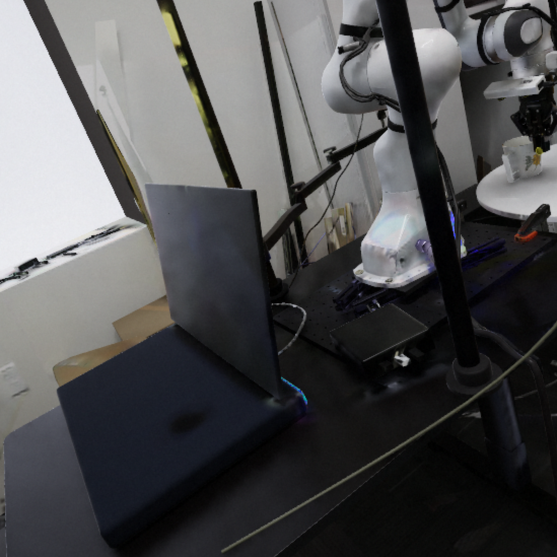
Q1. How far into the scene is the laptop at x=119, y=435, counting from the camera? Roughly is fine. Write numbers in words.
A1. seventy-five centimetres

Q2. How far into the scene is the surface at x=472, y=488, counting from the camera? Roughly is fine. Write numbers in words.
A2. one hundred thirty-six centimetres

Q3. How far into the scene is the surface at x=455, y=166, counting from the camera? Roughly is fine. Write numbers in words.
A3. two hundred thirteen centimetres

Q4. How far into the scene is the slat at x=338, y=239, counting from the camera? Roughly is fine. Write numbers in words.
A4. two hundred eight centimetres

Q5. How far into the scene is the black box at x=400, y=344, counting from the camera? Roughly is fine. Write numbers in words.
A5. sixty-nine centimetres

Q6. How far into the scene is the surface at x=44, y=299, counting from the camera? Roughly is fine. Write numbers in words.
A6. one hundred seventy-three centimetres

